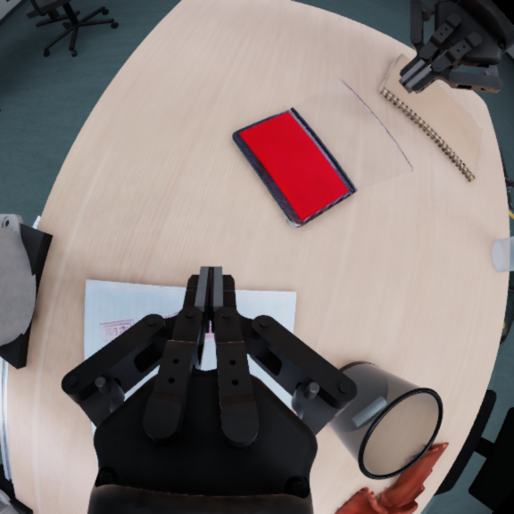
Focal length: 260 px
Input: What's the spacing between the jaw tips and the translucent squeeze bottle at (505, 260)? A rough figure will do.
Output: 43 centimetres
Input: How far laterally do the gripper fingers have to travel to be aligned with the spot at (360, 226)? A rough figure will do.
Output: 15 centimetres right
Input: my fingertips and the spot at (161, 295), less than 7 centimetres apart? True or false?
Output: False
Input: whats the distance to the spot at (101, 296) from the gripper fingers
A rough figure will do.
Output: 14 centimetres
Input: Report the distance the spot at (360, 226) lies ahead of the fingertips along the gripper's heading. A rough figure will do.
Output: 10 centimetres
